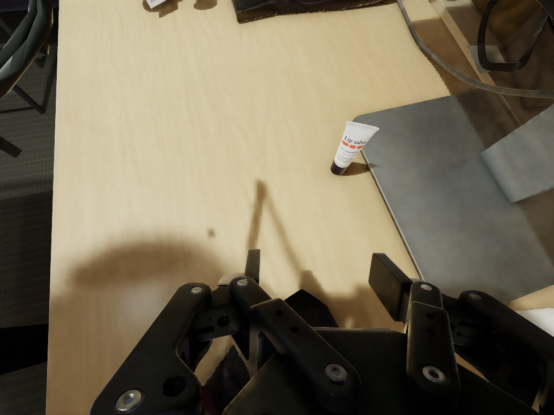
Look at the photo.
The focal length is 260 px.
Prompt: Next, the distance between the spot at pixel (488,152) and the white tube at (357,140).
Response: Roughly 18.6 cm in a straight line.

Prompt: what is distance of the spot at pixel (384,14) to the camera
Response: That's 41.1 cm.

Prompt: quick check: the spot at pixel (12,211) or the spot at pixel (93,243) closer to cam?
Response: The spot at pixel (93,243) is the nearer one.

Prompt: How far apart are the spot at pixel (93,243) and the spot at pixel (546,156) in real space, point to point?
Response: Looks like 45.3 cm.

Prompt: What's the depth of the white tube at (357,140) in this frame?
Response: Around 24.6 cm.

